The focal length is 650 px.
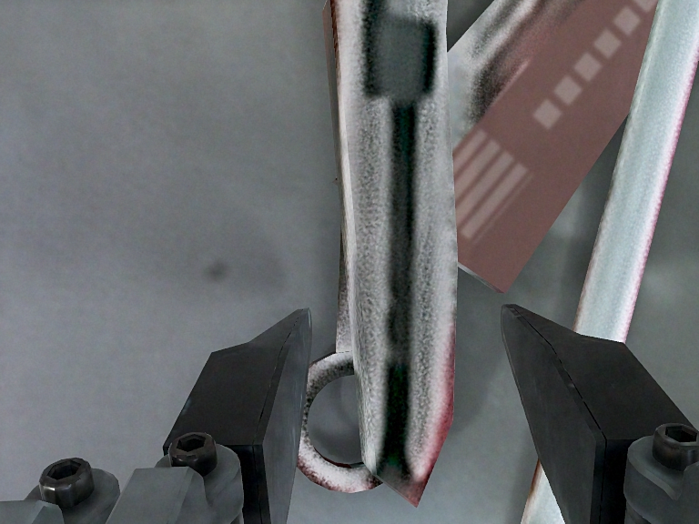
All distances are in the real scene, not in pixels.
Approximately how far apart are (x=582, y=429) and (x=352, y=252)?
0.212 ft

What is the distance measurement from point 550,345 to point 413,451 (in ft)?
0.15

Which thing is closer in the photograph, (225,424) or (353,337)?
(225,424)

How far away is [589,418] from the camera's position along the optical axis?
0.08m

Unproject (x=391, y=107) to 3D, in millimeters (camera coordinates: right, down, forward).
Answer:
(9, -32, 135)

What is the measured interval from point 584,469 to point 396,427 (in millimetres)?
56

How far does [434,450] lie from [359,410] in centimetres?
1.9

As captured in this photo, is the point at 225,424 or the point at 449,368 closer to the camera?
the point at 225,424

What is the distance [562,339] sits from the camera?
105mm

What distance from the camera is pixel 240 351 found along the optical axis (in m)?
0.10

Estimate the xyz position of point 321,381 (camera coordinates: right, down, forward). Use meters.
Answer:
(-0.006, 0.027, 0.146)

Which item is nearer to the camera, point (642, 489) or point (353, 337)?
point (642, 489)

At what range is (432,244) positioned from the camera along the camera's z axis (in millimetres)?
137

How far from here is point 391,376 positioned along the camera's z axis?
0.441 ft

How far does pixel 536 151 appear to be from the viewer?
160 mm

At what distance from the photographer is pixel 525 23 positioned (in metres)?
0.16

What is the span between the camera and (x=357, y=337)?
139 millimetres
